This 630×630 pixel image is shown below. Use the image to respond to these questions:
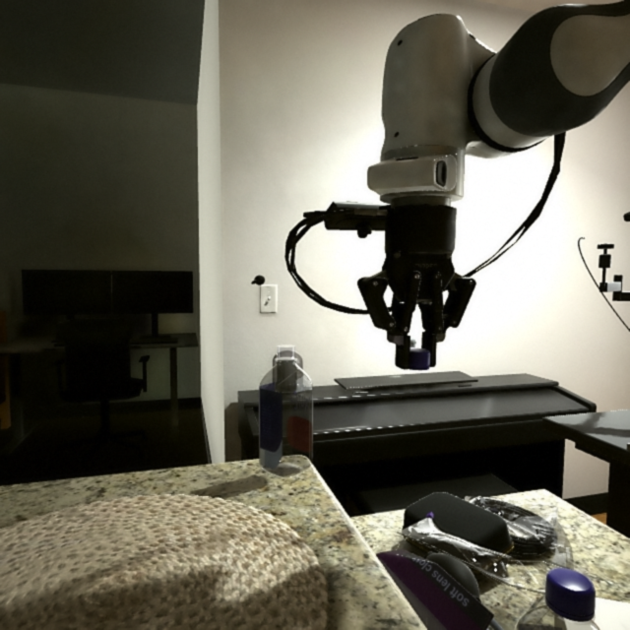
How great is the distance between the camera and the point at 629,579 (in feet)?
1.98

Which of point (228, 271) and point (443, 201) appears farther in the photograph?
point (228, 271)

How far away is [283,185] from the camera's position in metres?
1.85

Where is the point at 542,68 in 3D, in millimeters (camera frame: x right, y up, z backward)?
(184, 199, -371)

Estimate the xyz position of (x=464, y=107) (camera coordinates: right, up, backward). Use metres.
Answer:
(0.149, 0.207, -0.460)

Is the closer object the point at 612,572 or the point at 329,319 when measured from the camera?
the point at 612,572

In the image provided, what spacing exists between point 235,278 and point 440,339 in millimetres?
1403

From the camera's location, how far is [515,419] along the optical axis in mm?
1735

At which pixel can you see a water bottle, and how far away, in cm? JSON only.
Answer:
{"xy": [284, 437], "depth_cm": 61.9}

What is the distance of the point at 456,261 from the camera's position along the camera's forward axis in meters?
2.10

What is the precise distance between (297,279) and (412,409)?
132.1 centimetres

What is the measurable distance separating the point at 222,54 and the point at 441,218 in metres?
1.64

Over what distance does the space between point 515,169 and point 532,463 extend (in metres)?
1.37

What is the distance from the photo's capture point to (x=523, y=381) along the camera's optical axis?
2.03 metres

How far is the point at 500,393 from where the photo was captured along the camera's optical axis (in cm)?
194.9

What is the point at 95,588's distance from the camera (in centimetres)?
40.1

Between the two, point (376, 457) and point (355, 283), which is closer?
point (376, 457)

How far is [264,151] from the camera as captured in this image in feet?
5.97
